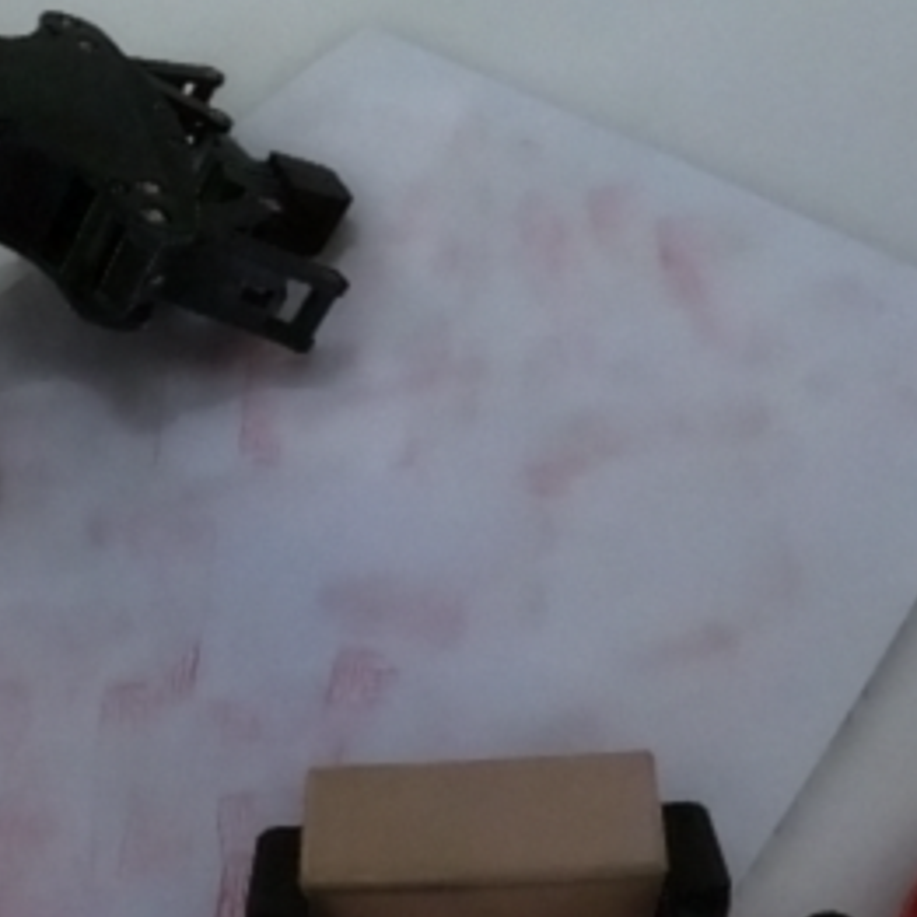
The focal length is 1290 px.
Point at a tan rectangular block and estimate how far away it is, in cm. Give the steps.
Location: (561, 852)
Edge pixels: (301, 869), (664, 852)
Size in pixels = √((664 - 301)² + (869 - 852)²) = 363 px
Real size ≈ 4.5 cm
Distance = focal length · real size / size in pixels = 1290 · 4.5 / 363 = 16.0 cm
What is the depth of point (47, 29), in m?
0.27
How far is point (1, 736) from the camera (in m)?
0.22
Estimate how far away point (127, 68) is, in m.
0.28
